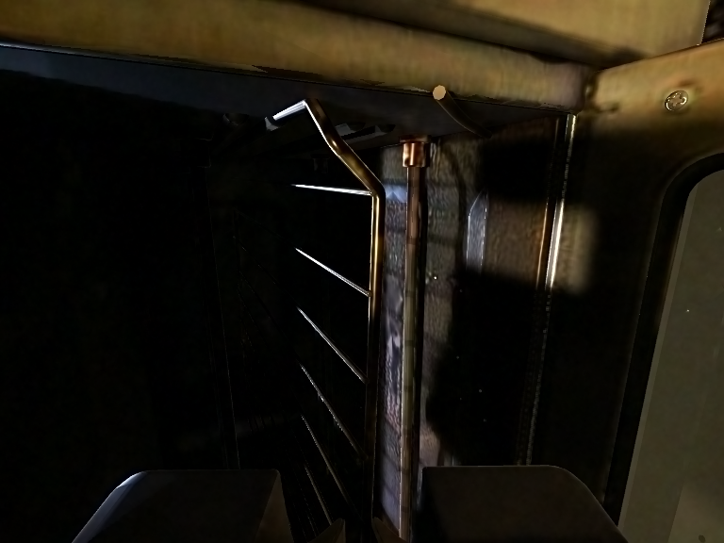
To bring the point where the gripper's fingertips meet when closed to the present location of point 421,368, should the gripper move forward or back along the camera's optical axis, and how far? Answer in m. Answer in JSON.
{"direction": "forward", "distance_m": 0.082}

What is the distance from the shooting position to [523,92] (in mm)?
98

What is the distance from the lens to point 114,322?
0.744 feet

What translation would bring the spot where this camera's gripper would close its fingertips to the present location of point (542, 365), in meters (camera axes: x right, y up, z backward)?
(0.072, 0.062, -0.002)

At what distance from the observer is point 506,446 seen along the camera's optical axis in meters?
0.154

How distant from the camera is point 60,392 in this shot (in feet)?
0.430

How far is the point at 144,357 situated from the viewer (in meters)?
0.321

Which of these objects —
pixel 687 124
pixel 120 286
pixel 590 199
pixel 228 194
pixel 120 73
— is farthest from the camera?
pixel 228 194

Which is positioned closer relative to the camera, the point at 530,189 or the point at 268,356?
the point at 530,189

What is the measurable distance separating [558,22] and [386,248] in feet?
0.537

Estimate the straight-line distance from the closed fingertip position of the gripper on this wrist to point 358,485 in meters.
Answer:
0.221

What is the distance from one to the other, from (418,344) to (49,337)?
174 mm

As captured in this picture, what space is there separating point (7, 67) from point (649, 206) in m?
0.150

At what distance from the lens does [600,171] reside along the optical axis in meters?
0.108

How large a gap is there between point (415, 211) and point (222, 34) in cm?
12.7

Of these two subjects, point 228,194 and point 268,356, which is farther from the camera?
point 268,356

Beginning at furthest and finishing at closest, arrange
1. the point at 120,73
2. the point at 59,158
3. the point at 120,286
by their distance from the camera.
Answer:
1. the point at 120,286
2. the point at 59,158
3. the point at 120,73

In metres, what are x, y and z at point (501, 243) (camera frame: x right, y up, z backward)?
(0.057, 0.011, -0.143)

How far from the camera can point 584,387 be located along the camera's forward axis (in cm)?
12.1

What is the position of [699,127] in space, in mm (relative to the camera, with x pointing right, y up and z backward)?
(83, 36, -87)

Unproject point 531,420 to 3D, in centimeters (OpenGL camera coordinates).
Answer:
(6.9, -6.1, -14.4)

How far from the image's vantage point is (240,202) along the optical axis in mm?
331

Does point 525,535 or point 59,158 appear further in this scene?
point 59,158

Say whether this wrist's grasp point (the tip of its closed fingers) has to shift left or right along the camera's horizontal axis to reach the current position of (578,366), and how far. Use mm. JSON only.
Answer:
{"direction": "right", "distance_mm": 77}

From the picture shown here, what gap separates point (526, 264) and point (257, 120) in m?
0.111

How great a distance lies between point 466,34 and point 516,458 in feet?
0.516

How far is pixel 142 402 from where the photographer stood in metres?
0.285
